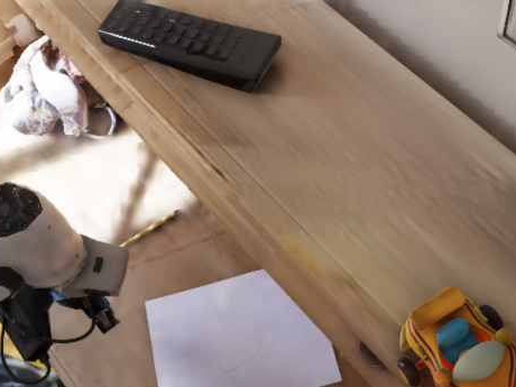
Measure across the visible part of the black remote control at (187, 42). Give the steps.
Physical span ≈ 6.5 cm
Edge pixels: (181, 70), (194, 15)
Apparent span = √((194 - 181)² + (70 - 15)²) = 57 px
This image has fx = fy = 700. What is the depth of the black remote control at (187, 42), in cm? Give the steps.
Depth = focal length × physical span / apparent span = 700 × 6.5 / 57 = 79.8 cm
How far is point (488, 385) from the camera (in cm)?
54.4
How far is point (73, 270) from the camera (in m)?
0.85
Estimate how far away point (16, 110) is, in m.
1.26
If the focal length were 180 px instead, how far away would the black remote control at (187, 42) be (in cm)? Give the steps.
Depth = focal length × physical span / apparent span = 180 × 6.5 / 57 = 20.5 cm
